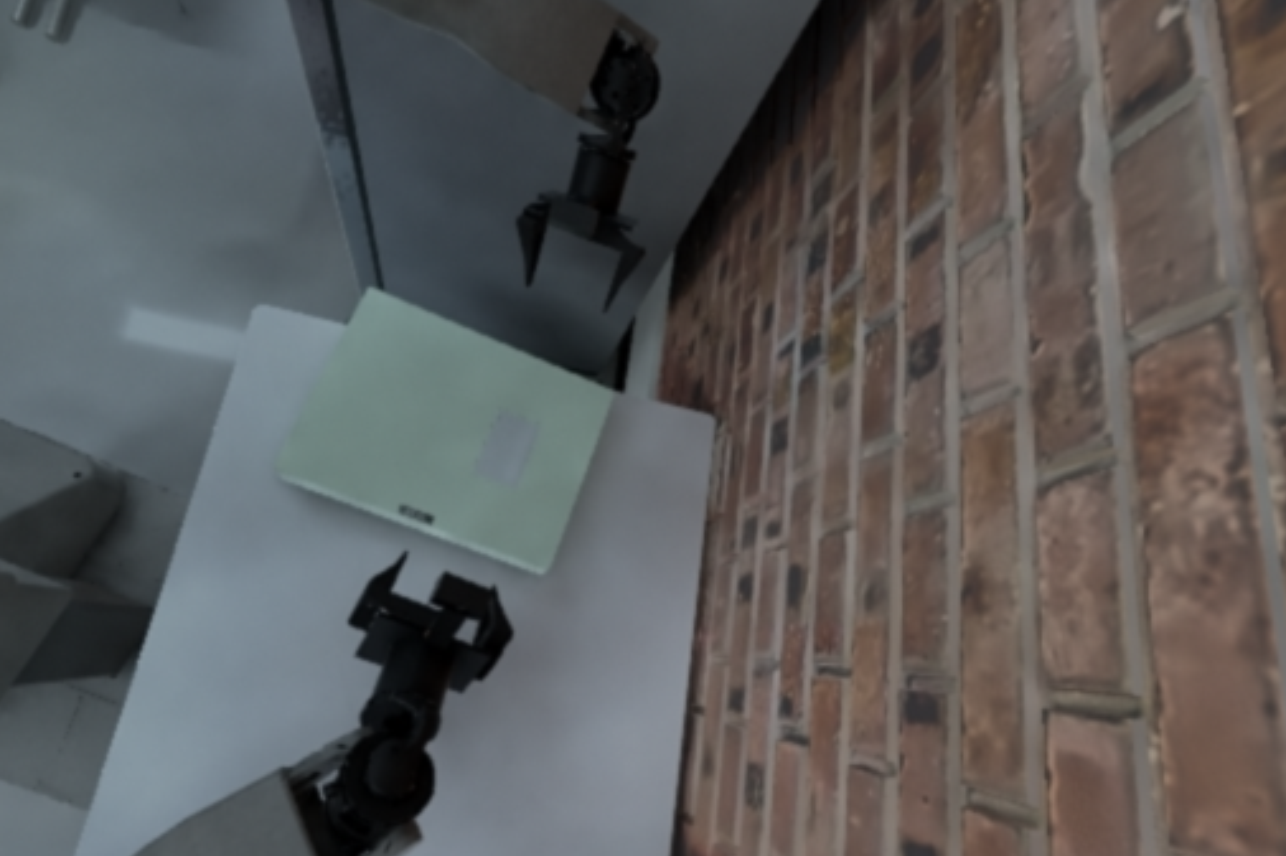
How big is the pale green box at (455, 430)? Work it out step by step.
True size ~ 31.7 cm
Edges: (317, 379), (584, 479)
Apparent size = sqrt((584 - 317)**2 + (479 - 379)**2) = 285 px
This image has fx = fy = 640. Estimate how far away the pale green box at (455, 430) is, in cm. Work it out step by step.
Distance = focal length * true size / apparent size = 640 * 31.7 / 285 = 71.2 cm
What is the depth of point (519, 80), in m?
0.564
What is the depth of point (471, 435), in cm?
74.2
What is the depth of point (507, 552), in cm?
72.8
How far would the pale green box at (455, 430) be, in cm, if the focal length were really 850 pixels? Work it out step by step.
Distance = focal length * true size / apparent size = 850 * 31.7 / 285 = 94.5 cm
